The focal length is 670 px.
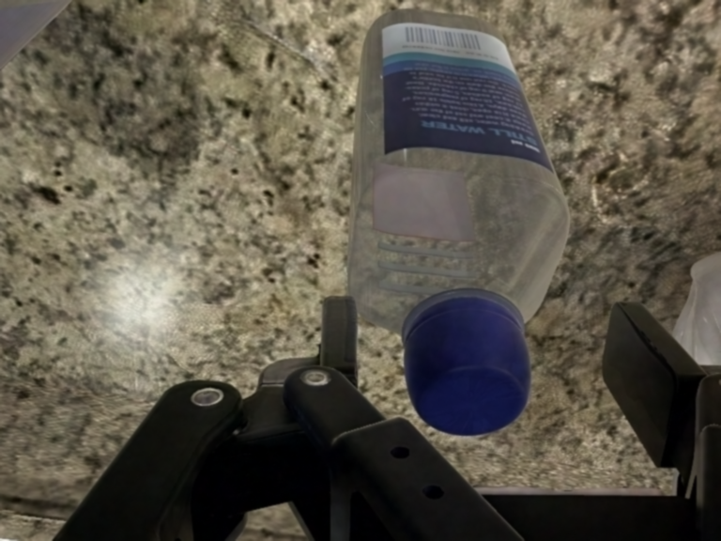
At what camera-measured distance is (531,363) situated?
41.7cm

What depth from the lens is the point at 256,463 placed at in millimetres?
114

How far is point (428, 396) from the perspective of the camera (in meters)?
0.157

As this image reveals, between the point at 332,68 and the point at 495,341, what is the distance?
0.181 m

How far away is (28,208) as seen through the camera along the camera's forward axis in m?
0.348

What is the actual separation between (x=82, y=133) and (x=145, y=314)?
0.120 m

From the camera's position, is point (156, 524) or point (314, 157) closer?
point (156, 524)

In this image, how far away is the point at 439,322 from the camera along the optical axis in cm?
16.0

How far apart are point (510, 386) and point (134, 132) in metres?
0.236

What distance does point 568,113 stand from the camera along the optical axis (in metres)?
0.307

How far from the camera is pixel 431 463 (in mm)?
91

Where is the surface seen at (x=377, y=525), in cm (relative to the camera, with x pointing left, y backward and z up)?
(-0.3, -10.0, -3.8)

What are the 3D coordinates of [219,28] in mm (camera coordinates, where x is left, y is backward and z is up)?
(60, -285, 103)

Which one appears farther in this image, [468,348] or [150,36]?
[150,36]

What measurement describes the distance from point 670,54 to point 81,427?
39.0 cm

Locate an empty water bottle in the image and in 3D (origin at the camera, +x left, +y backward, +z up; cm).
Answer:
(417,222), at (-1.5, -17.5, 1.3)

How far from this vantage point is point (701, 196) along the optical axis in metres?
0.335

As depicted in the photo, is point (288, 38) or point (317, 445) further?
point (288, 38)
